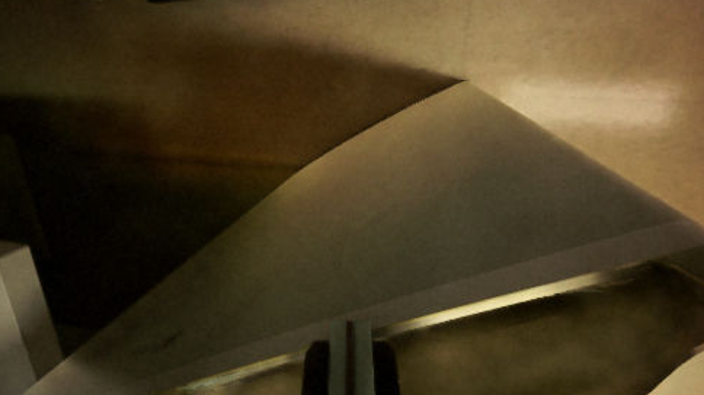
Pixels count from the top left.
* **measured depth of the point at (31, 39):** 102.7 centimeters.
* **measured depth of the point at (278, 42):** 89.4 centimeters.
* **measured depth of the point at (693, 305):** 8.2 centimeters.
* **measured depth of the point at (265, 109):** 95.5 centimeters.
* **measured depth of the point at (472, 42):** 81.2 centimeters.
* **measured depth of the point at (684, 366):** 7.7 centimeters.
